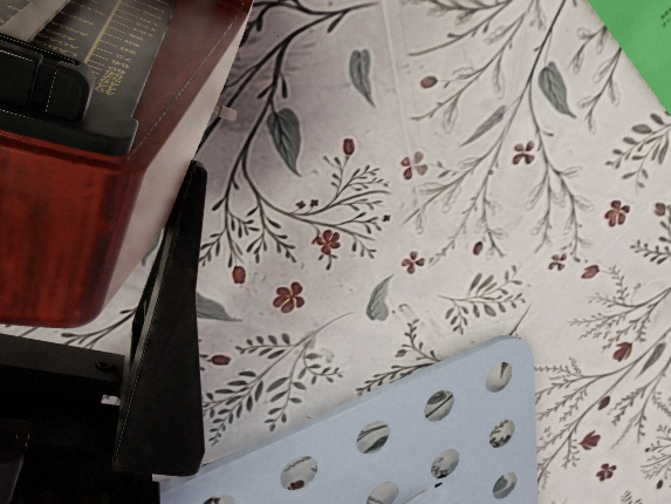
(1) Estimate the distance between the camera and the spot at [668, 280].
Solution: ~37.7 centimetres
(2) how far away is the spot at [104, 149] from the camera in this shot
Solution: ~7.9 centimetres
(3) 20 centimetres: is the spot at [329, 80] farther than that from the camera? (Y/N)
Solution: Y
